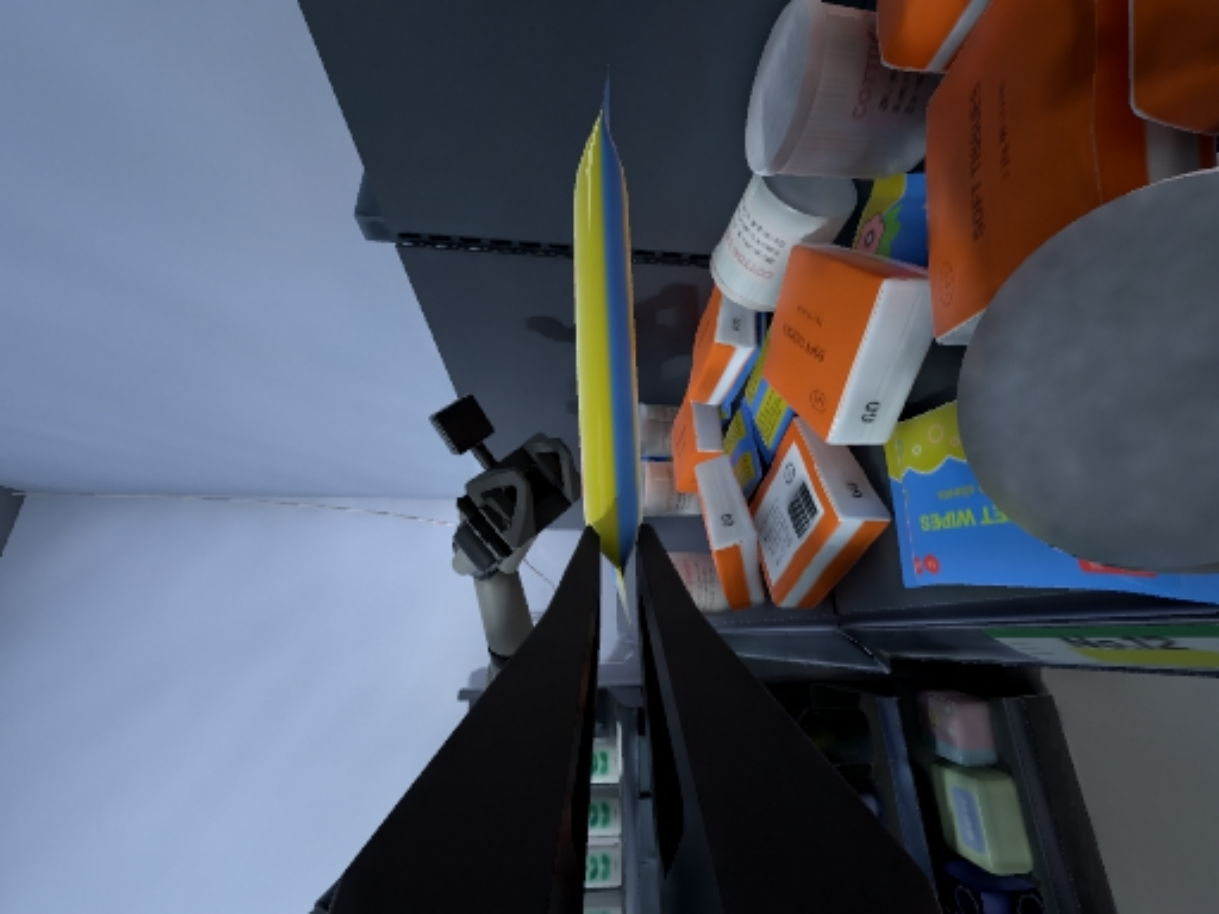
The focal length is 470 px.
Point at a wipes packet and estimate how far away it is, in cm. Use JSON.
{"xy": [608, 386], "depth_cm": 10.5}
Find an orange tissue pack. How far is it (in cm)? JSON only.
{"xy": [734, 565], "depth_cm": 37.8}
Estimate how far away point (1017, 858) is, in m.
0.990
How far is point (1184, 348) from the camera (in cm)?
8.3
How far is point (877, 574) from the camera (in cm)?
28.3
